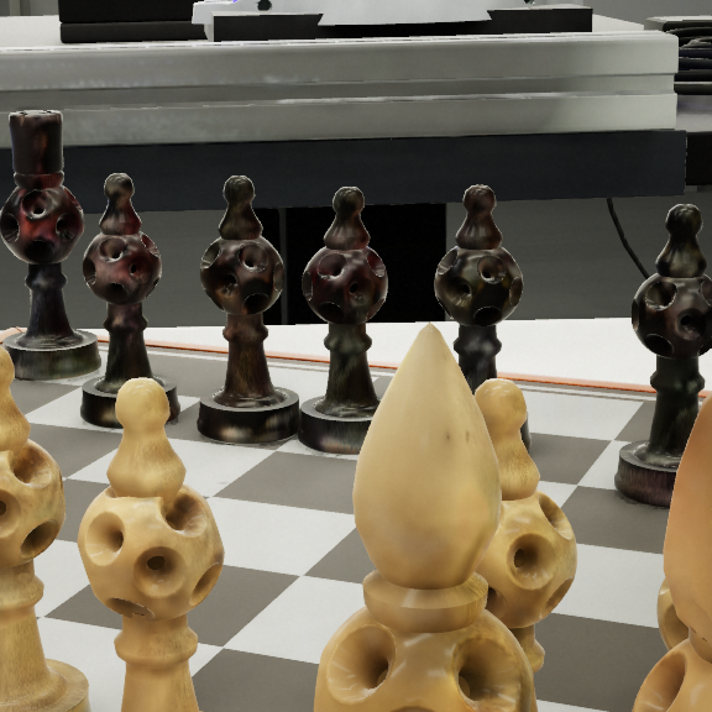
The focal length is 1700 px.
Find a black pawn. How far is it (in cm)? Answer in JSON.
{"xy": [495, 287], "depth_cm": 41.4}
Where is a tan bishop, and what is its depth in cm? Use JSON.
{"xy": [412, 450], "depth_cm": 17.8}
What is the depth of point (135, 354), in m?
0.460
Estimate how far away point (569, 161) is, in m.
0.747
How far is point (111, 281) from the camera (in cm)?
44.9
